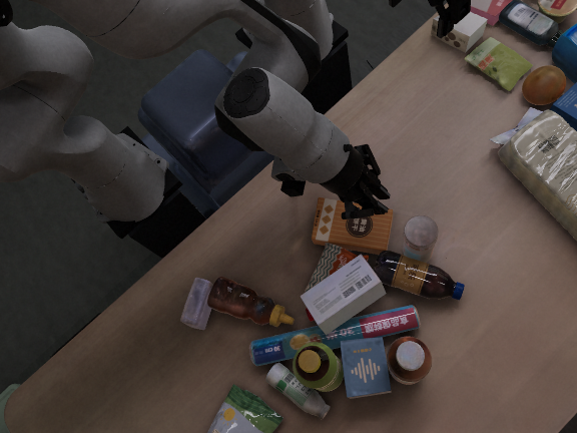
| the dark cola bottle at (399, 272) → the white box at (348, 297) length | 10.8 cm |
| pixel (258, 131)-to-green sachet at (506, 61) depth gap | 38.2 cm |
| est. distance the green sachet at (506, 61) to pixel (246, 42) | 56.4 cm |
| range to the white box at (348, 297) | 79.9 cm |
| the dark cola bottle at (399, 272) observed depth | 84.1 cm |
